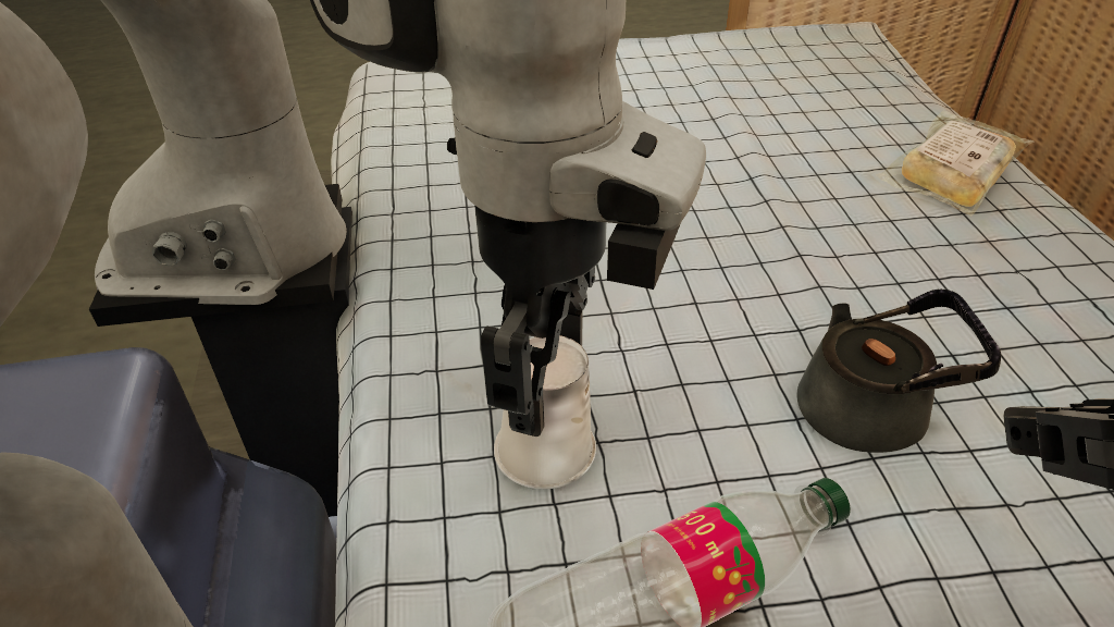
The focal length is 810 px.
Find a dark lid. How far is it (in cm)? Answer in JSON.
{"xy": [867, 347], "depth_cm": 58.2}
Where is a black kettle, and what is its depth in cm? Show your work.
Location: (880, 417)
Edge pixels: (813, 428), (962, 297)
Size in the image = sqrt((962 - 813)**2 + (428 - 297)**2) = 198 px
True size ~ 14.3 cm
Depth = focal length * true size / size in the image = 810 * 14.3 / 198 = 58.5 cm
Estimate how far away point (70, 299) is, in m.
1.914
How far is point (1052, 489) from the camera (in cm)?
56.0
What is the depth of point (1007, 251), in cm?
76.7
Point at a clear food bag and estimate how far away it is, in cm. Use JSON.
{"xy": [966, 164], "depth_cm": 81.7}
